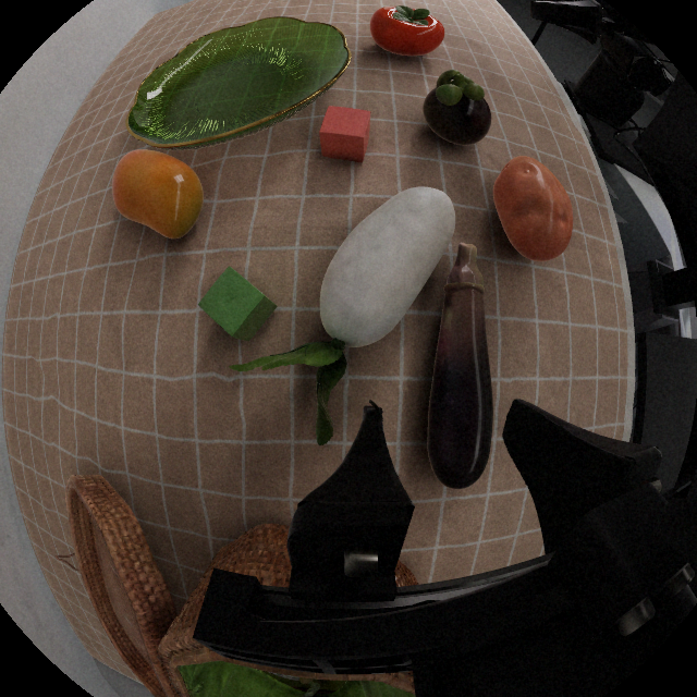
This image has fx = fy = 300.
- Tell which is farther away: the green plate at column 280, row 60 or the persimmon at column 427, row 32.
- The green plate.
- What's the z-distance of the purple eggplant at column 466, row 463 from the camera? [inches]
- 6.5 inches.
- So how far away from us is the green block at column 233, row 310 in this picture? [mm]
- 176 millimeters.
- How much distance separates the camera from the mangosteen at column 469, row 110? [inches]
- 6.7 inches.
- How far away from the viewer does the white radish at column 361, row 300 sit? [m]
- 0.157 meters.
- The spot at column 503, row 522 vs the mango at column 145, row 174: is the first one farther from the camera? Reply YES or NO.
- YES.
